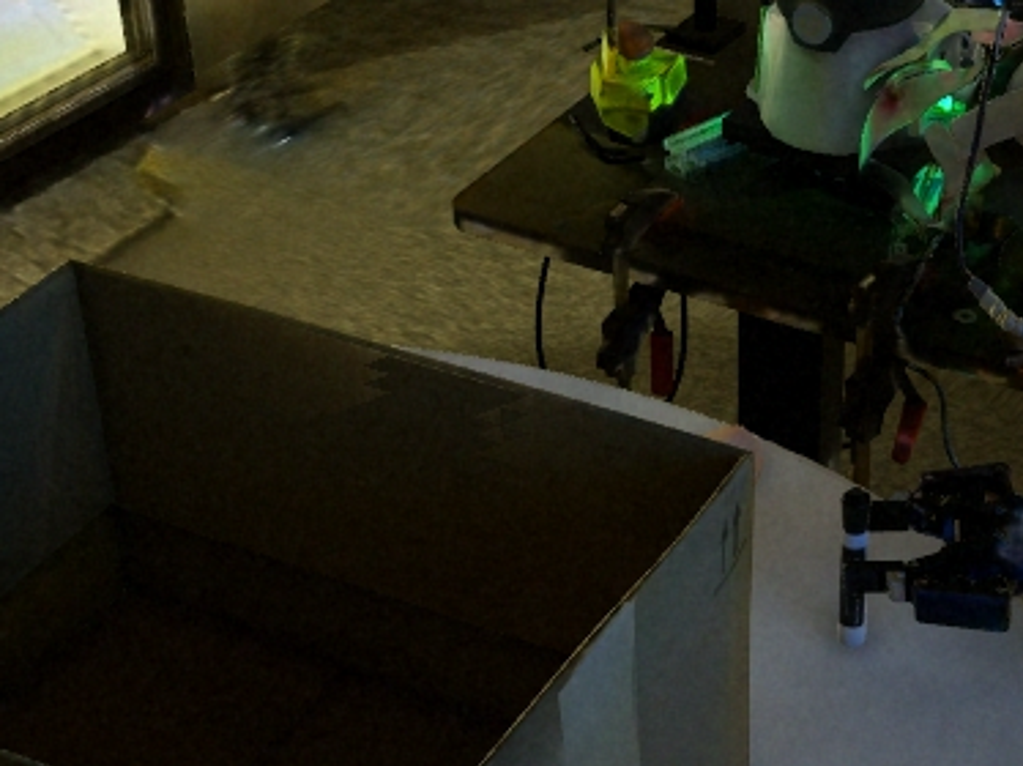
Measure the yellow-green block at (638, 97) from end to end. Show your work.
True size: about 10.8 cm
Endpoints: (638, 21), (638, 147)
Size in the image = 147 - 21 = 126 px
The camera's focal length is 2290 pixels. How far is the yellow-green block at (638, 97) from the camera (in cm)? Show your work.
Depth = focal length * true size / size in the image = 2290 * 10.8 / 126 = 196.3 cm
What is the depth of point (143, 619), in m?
1.498
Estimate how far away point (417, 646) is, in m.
1.422
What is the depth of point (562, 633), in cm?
134.3
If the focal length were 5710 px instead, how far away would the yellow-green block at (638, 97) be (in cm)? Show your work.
Depth = focal length * true size / size in the image = 5710 * 10.8 / 126 = 489.4 cm
